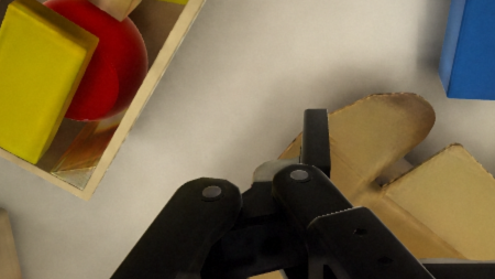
Prompt: Estimate the left/right move needed to align the gripper with the flat yellow block at pixel (x=18, y=95).
Response: 0.146 m left.

Prompt: Tool tip moves 0.1 m along its heading. Still short of the flat yellow block at pixel (x=18, y=95) afterwards?
Response: Nope.

Prompt: How distant is the spot at pixel (x=184, y=85) from the gripper fingertips?
Response: 0.151 m.

